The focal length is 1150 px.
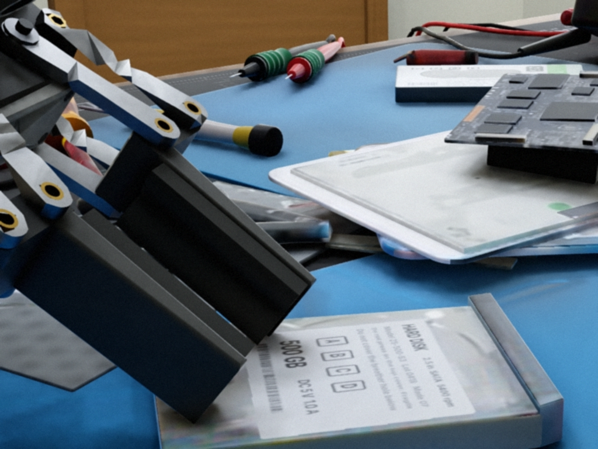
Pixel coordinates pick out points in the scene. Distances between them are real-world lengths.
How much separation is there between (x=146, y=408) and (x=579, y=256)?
177 mm

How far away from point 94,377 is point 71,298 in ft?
0.200

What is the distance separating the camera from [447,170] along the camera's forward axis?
0.458 m

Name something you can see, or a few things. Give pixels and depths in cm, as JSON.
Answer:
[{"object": "blue circuit board", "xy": [536, 116], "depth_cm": 46.1}, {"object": "white flat panel", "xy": [447, 193], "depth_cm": 43.4}, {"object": "red multimeter probe", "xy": [303, 64], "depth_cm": 69.1}]

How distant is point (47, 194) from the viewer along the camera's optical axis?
0.898 feet

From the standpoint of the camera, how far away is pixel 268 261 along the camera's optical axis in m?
0.320

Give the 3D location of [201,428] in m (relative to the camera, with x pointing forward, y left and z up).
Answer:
(0.285, 0.024, -0.051)

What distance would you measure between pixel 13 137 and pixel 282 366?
9.5 cm

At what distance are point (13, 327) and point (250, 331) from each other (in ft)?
0.301

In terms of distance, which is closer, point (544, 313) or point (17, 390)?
point (17, 390)

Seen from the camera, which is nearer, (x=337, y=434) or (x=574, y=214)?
(x=337, y=434)

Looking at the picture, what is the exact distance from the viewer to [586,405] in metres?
0.312

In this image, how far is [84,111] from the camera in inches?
26.08

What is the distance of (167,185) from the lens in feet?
1.045

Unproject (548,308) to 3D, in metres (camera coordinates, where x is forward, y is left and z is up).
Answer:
(0.373, -0.081, -0.027)

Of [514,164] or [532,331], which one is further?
[514,164]

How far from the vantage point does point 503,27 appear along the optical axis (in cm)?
83.6

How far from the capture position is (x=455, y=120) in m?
0.605
